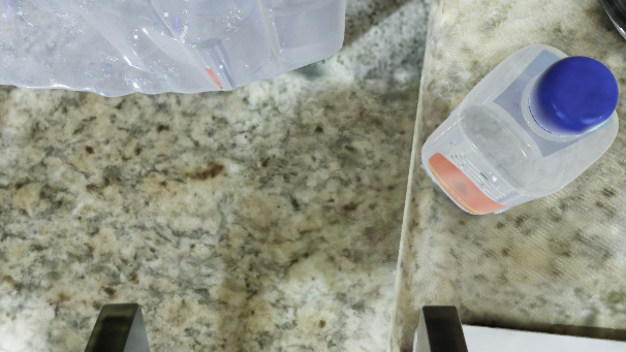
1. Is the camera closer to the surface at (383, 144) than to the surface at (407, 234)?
No
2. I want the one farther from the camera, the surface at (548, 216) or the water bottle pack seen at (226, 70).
The water bottle pack seen at (226, 70)
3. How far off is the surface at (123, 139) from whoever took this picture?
56 centimetres
